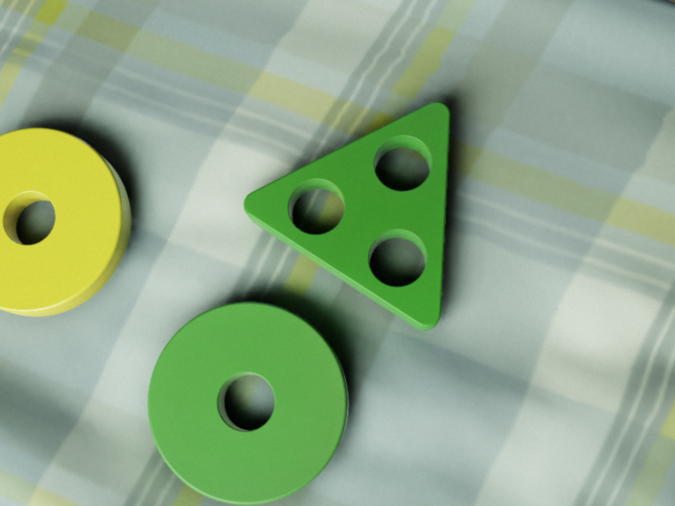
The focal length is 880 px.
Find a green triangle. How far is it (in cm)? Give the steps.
Pixel: (356, 228)
Edge pixels: (340, 147), (432, 329)
Size in pixels = sqrt((432 - 340)**2 + (329 - 147)**2) = 204 px
Physical size ~ 4.6 cm
Distance = focal length * physical size / size in pixels = 880 * 4.6 / 204 = 19.8 cm
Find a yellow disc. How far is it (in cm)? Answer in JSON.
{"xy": [95, 214], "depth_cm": 20.6}
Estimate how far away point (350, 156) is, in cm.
20.1
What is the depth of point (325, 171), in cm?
20.1
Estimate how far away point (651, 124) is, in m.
0.203
